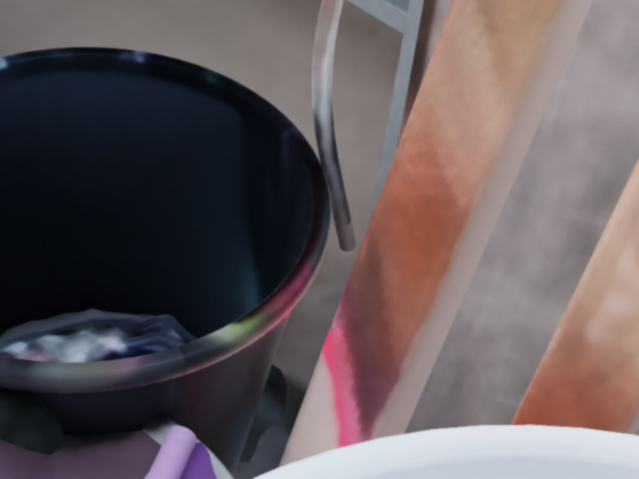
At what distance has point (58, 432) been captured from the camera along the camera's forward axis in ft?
2.124

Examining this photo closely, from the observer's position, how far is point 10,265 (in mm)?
938

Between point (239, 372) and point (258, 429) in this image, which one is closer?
point (239, 372)

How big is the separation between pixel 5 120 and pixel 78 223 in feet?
0.392

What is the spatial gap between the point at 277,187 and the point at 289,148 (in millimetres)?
38

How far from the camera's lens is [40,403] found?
0.658m

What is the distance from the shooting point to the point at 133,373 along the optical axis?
646 millimetres

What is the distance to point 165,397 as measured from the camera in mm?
693

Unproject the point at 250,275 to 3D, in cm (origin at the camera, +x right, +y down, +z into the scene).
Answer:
(-5.5, 2.9, 90.4)

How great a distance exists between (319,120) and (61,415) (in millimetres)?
250

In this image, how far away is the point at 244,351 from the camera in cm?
71.0

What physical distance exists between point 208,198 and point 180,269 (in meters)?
0.087

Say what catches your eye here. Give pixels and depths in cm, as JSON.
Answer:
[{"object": "thin grey curved tube", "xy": [344, 233], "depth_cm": 85.7}]

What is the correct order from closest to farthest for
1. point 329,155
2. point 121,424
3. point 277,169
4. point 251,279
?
point 121,424 → point 329,155 → point 277,169 → point 251,279

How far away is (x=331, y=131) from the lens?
2.500ft

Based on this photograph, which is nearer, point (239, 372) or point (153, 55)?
point (239, 372)

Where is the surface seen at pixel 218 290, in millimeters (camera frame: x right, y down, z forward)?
(-85, 43, 951)

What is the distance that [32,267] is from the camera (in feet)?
3.129
